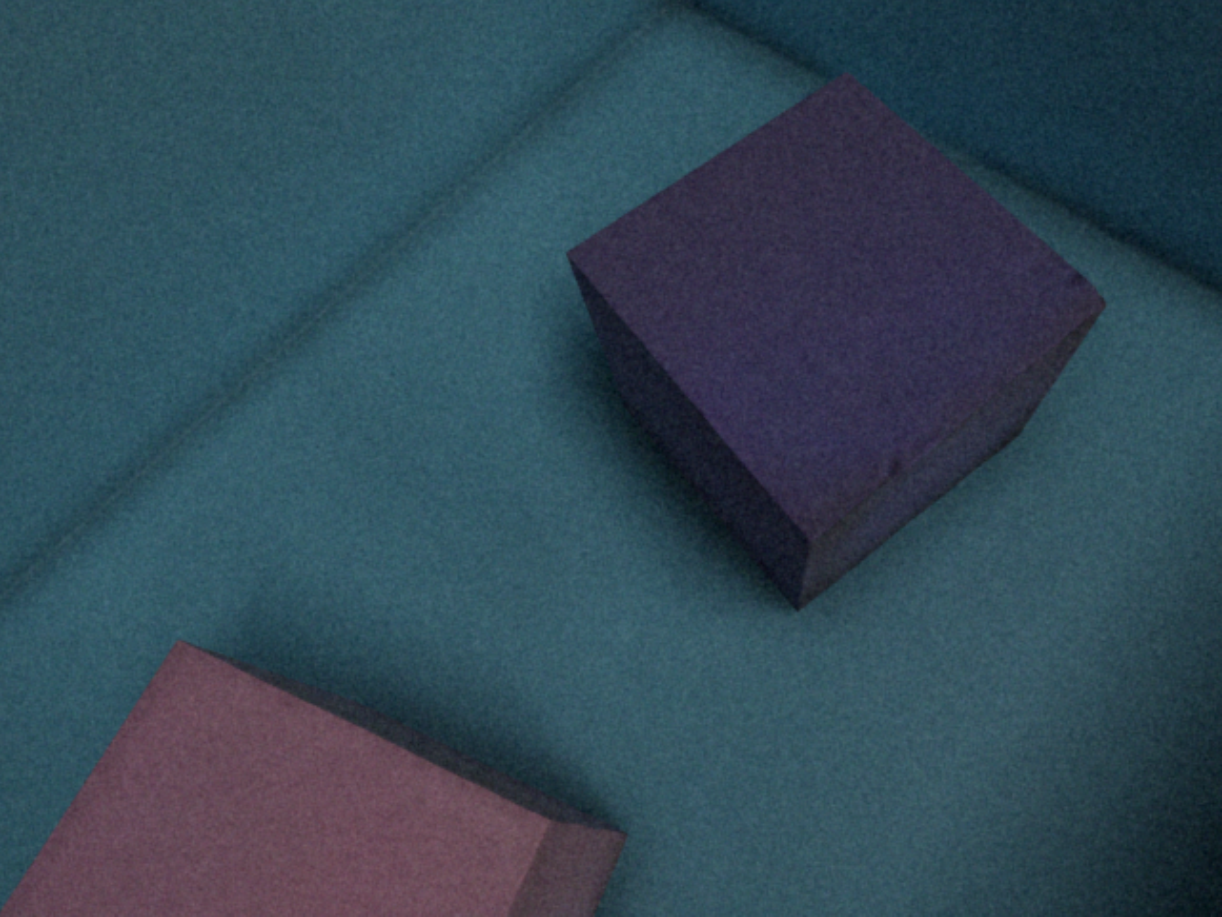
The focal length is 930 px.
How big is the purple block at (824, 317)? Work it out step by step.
Physical span ≈ 7.6 cm
Edges: (660, 449), (984, 190)
Span in pixels = √((984 - 660)² + (449 - 190)²) = 415 px
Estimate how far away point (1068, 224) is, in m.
0.22
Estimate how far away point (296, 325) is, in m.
0.22
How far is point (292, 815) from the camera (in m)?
0.12
